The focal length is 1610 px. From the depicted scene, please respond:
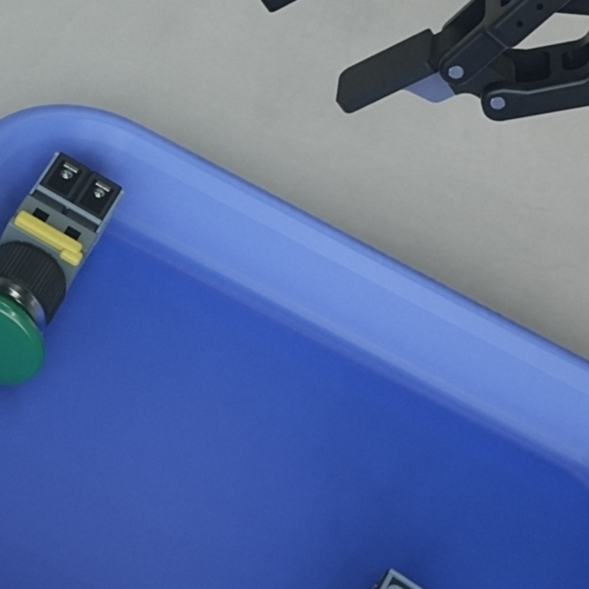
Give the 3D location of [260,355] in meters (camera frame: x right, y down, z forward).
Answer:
(-0.012, 0.021, 0.568)

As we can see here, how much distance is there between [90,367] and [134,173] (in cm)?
7.7

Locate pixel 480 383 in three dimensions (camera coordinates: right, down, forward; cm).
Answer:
(6.7, 3.2, 58.0)

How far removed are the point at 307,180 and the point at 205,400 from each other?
0.410ft

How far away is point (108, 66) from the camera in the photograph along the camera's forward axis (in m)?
0.637

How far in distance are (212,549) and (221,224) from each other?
0.405ft

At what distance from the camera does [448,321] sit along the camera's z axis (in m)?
0.573

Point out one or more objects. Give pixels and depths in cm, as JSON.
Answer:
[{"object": "push button switch", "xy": [49, 218], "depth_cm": 52.7}]

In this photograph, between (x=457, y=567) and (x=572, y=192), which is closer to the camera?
(x=457, y=567)

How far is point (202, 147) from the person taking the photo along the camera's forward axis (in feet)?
2.057

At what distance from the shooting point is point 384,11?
71.8 centimetres

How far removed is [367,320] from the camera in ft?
1.900

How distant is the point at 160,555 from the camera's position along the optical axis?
50.5 cm

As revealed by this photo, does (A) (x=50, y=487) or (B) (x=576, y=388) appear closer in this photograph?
(A) (x=50, y=487)

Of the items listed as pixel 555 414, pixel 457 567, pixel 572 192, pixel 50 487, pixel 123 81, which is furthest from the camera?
pixel 572 192

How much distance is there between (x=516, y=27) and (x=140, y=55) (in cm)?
17.9

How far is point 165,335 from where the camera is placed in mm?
559

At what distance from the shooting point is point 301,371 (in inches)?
22.42
